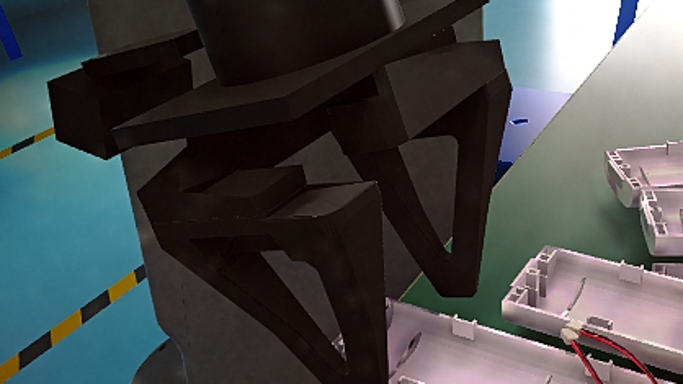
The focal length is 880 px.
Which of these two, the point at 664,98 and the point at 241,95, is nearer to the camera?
the point at 241,95

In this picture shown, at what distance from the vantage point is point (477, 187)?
28.5 centimetres

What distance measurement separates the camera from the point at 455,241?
299 millimetres

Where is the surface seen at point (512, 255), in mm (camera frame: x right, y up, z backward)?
(76, -29, -390)

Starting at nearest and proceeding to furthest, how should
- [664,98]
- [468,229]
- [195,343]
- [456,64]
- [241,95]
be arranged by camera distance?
[241,95]
[456,64]
[468,229]
[195,343]
[664,98]

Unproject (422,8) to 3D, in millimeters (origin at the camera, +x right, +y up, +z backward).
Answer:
(25, 56, -266)

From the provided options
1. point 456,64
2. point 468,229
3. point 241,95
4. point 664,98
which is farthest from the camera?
point 664,98

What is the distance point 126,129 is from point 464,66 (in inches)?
3.93

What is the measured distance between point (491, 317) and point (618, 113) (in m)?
0.223

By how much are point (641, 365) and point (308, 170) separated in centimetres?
22.5

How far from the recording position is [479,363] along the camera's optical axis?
0.981 feet

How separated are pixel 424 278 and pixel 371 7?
0.172 metres

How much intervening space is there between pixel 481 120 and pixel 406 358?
3.49 inches

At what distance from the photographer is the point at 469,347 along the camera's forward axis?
11.93 inches

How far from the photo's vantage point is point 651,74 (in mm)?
574

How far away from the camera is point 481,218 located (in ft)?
0.954

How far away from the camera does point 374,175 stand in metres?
0.310

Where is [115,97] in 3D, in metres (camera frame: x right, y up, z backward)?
(-0.073, 0.031, -0.295)

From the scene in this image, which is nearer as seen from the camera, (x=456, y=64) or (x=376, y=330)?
(x=376, y=330)

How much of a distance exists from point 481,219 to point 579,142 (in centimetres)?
21.9

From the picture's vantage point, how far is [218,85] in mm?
255

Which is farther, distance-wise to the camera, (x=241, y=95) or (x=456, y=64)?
(x=456, y=64)

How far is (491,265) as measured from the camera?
385 mm
